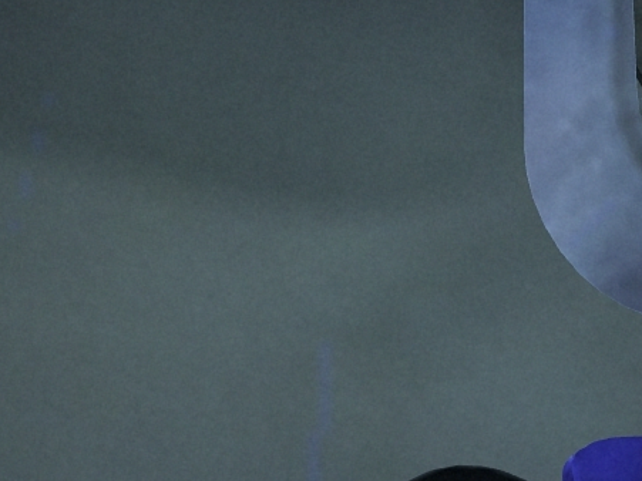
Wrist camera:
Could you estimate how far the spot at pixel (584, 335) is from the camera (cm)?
Around 69.5 centimetres.

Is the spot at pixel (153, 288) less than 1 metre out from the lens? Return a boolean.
true

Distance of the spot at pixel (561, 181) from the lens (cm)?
13.2 centimetres from the camera.

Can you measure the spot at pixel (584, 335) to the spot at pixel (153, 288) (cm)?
roughly 19.1 centimetres

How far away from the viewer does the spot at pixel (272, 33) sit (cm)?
Maybe 70.3 centimetres.

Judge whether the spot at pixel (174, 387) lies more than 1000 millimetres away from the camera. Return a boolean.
false

